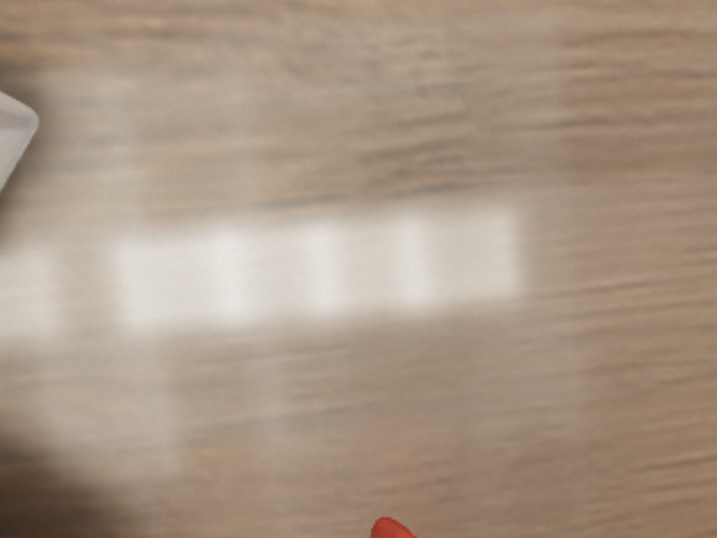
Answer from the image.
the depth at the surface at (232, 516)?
0.192 metres
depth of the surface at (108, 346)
0.191 metres
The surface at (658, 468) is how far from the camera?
0.190 metres
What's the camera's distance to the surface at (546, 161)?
0.187 metres
